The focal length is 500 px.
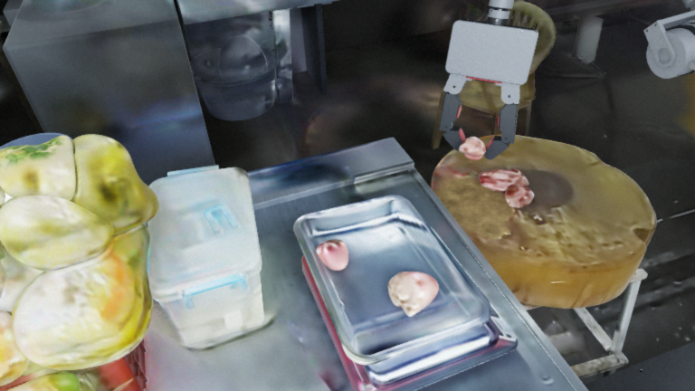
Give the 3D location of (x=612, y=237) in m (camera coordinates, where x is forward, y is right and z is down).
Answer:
(1.261, 0.666, 0.106)

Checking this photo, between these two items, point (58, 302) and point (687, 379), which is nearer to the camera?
point (58, 302)

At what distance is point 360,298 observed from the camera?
0.923m

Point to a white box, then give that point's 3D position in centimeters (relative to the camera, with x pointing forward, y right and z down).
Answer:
(229,294), at (91.3, -21.5, 18.1)

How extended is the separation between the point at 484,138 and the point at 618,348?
0.771 m

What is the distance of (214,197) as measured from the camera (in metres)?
1.050

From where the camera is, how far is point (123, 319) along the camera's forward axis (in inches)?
30.98

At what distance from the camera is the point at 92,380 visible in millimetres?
833

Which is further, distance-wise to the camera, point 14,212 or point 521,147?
point 521,147

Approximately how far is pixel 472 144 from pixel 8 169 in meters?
0.927

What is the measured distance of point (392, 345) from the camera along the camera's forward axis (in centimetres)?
84.4

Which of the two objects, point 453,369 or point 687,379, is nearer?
point 453,369

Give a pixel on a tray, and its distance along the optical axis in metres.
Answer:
(360, 325), 0.878 metres

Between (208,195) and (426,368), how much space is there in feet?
1.837

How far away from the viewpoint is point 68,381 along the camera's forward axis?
29.40 inches

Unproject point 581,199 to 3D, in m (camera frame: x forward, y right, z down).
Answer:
(1.375, 0.642, 0.011)

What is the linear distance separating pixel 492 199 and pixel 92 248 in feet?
3.266

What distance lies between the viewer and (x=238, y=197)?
1.047 metres

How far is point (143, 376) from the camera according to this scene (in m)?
0.914
